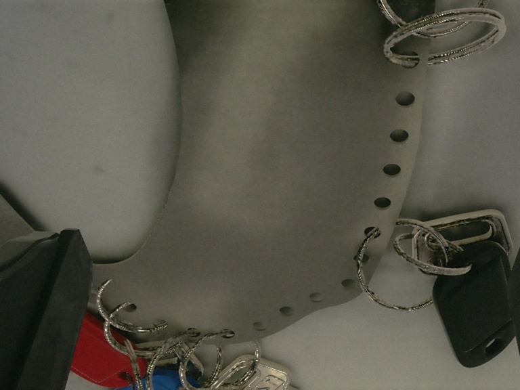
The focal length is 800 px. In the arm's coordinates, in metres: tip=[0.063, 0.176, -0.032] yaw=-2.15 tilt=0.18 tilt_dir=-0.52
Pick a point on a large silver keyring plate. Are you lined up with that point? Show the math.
Large silver keyring plate: at (308, 193)
Where the gripper would land: (306, 118)
Offset right in the picture ≈ 0.001 m
Offset up in the picture ≈ -0.021 m
Picture right, in the arm's axes = (cos(yaw), sin(yaw)) = (cos(-2.15), sin(-2.15)) = (-0.547, -0.837)
Picture up, in the arm's axes = (-sin(yaw), cos(yaw)) = (0.837, -0.547)
Move = offset right · picture right + offset up · picture up = 0.001 · (-0.547, -0.837) + (-0.021) · (0.837, -0.547) = (-0.018, 0.011) m
Target = tip + move = (0.063, 0.176) + (-0.018, 0.011) = (0.045, 0.187) m
Length of the move = √((-0.018)² + 0.011²) = 0.021 m
Lined up (within 0.02 m)? 0.021 ≥ 0.02, so no
